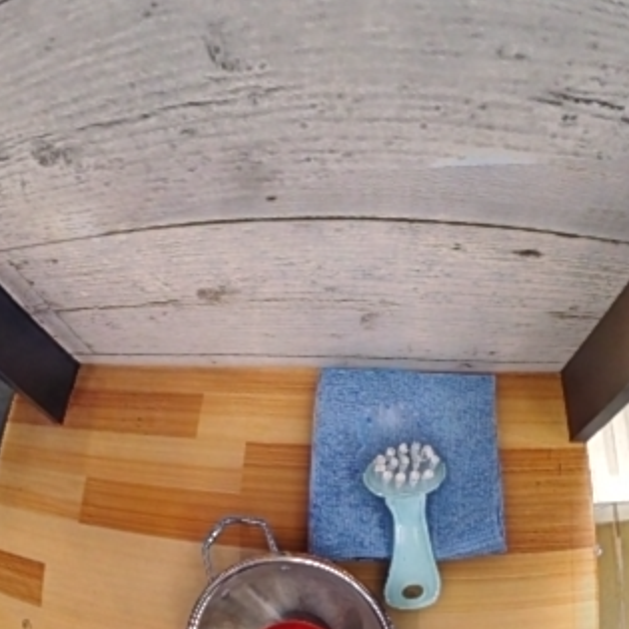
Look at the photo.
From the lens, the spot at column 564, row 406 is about twenty-three centimetres away.
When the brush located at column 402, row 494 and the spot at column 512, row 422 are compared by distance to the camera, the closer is the brush located at column 402, row 494.
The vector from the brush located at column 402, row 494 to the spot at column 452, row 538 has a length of four centimetres.
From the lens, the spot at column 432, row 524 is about twenty centimetres away.
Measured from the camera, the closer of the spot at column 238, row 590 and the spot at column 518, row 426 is the spot at column 238, row 590.
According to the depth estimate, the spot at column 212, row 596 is seventeen centimetres from the camera.
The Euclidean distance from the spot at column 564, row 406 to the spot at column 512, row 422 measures four centimetres.
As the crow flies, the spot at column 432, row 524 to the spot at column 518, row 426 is eight centimetres.
